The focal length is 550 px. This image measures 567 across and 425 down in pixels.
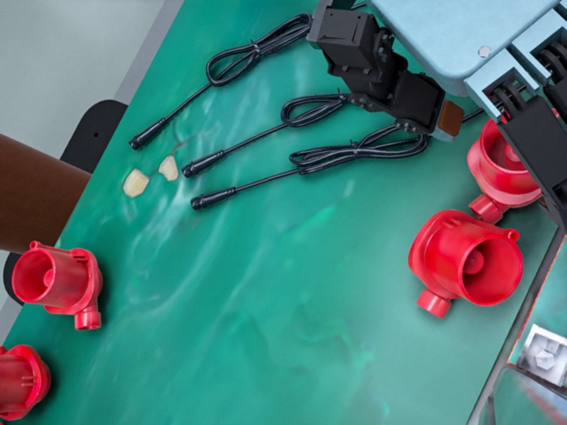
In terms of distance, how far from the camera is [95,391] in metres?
0.47

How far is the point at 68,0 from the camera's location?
1.72 m

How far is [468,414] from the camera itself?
0.37m

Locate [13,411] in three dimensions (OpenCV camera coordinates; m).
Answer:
(-0.228, 0.168, 0.466)

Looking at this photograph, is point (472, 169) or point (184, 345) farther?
point (184, 345)

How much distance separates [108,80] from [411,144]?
1336mm

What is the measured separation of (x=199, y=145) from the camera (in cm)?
49.8

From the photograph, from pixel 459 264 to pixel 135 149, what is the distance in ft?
1.05

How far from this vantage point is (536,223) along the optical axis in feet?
1.25

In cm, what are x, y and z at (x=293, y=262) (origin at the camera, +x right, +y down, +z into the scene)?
(0.8, 3.9, 43.9)

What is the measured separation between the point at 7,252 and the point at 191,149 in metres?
1.28

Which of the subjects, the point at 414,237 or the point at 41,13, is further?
the point at 41,13

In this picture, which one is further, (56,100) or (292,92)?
(56,100)

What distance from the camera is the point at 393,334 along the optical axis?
398 millimetres

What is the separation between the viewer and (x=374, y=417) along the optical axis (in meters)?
0.39

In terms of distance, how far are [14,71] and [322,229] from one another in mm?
1624

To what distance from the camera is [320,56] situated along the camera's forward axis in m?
0.48
